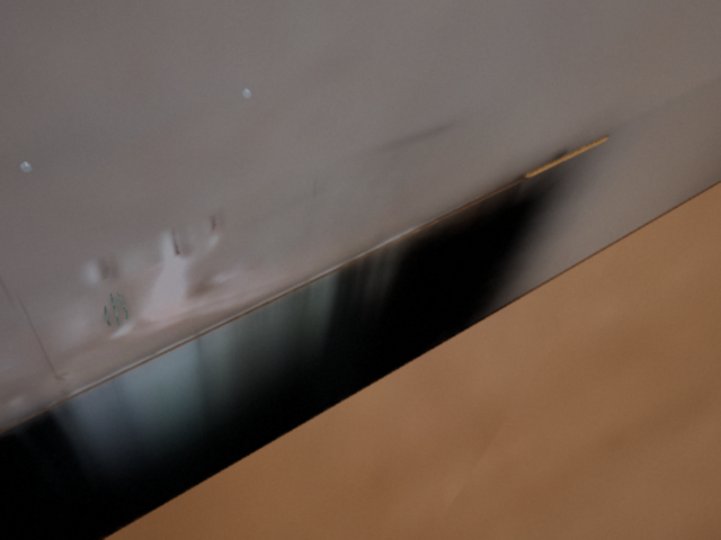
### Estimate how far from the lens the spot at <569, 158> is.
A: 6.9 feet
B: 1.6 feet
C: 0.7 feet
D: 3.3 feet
A: 6.9 feet

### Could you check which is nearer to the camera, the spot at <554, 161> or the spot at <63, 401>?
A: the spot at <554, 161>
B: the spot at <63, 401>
B: the spot at <63, 401>

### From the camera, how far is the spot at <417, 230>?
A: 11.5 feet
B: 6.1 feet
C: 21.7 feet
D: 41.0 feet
B: 6.1 feet

